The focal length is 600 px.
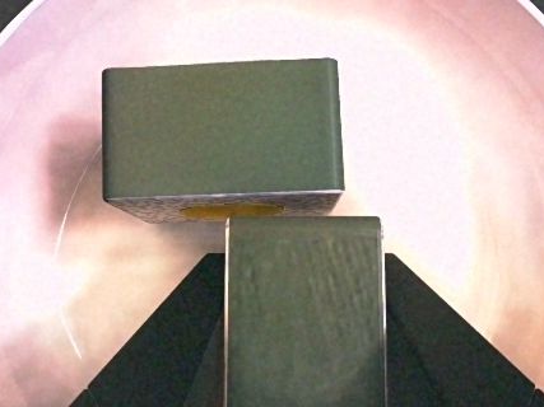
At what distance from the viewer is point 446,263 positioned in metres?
0.122

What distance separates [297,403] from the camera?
0.242 ft

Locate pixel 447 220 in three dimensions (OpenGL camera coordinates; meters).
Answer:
(0.036, -0.004, -0.123)

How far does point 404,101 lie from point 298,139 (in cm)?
4.6

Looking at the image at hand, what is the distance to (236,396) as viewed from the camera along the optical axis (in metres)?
0.074

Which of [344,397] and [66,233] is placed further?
[66,233]

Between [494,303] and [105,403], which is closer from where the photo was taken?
[105,403]

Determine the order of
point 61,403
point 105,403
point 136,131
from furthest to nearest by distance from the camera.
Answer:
1. point 61,403
2. point 136,131
3. point 105,403

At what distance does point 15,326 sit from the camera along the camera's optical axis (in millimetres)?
113

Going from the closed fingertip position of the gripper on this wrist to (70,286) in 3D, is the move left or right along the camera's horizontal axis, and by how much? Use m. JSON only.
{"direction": "left", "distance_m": 0.043}

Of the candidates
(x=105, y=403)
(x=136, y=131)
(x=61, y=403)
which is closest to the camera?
(x=105, y=403)

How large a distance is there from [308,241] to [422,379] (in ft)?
0.071

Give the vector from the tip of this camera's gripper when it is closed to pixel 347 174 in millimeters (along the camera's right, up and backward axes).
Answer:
(12, 18, -27)

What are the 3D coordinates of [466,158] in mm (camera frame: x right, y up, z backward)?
(40, 9, -123)

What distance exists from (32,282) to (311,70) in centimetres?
6.9

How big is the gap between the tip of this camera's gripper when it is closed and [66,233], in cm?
5.1

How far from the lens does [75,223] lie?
12.3 cm

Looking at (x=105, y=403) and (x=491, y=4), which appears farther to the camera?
(x=491, y=4)

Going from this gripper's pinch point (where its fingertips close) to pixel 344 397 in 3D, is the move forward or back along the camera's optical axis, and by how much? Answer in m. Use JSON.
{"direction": "back", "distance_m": 0.023}

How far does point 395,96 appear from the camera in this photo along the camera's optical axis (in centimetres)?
12.6

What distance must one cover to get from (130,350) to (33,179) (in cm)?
6.2

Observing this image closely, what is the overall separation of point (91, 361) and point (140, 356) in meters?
0.057

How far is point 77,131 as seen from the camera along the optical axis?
0.400 feet

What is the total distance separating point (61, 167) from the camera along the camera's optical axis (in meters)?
0.121

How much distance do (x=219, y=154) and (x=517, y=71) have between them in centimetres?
6.0

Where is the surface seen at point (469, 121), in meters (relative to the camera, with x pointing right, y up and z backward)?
(0.040, 0.017, -0.122)

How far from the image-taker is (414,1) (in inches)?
4.53
